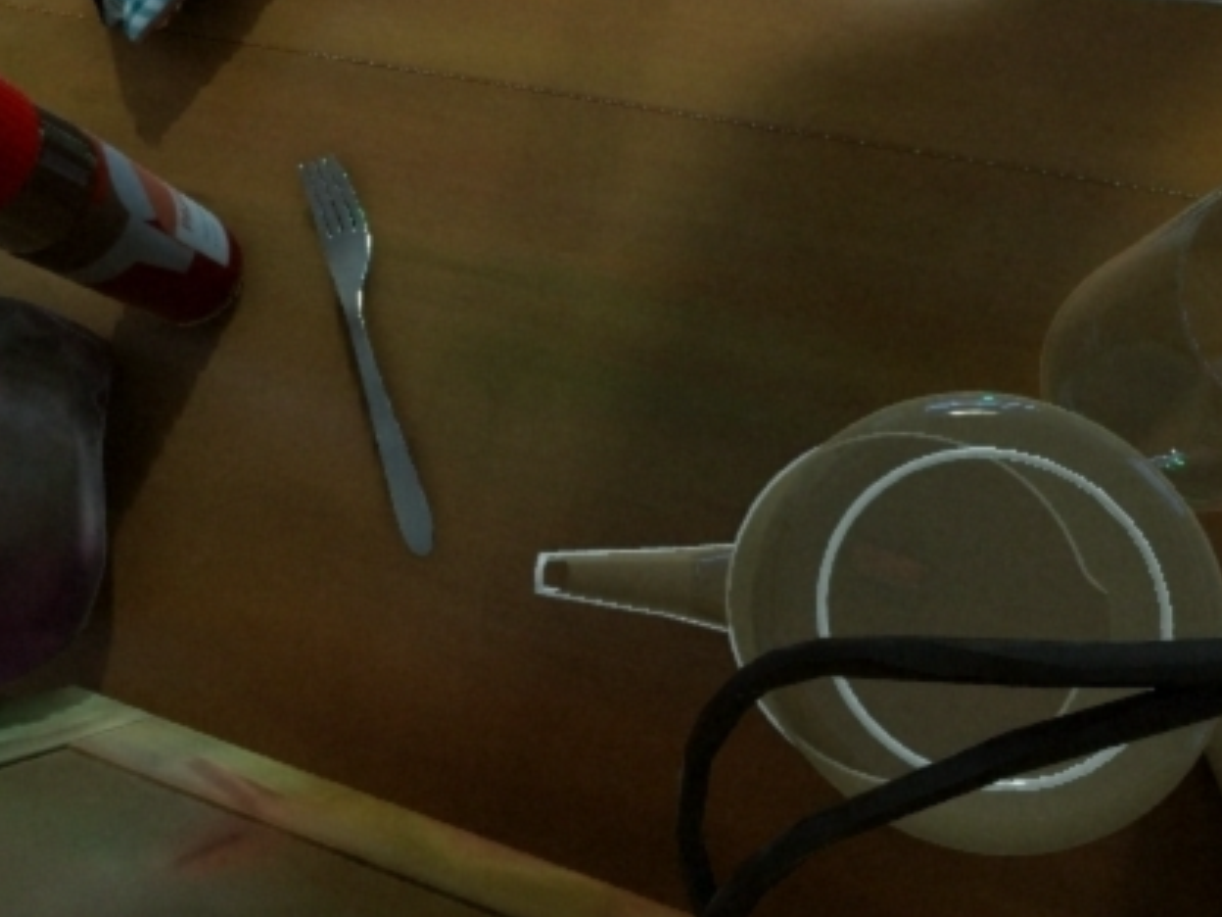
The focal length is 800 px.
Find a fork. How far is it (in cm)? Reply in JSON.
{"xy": [418, 518], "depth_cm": 32.7}
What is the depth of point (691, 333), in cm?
32.4
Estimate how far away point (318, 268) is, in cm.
35.7
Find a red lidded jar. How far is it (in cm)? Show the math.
Location: (148, 233)
Endpoints: (80, 284), (150, 173)
Size in pixels = √((150 − 80)² + (284 − 173)²) = 131 px
True size ≈ 5.0 cm
Depth = focal length × true size ÷ size in pixels = 800 × 5.0 ÷ 131 = 30.5 cm
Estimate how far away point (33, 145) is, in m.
0.257
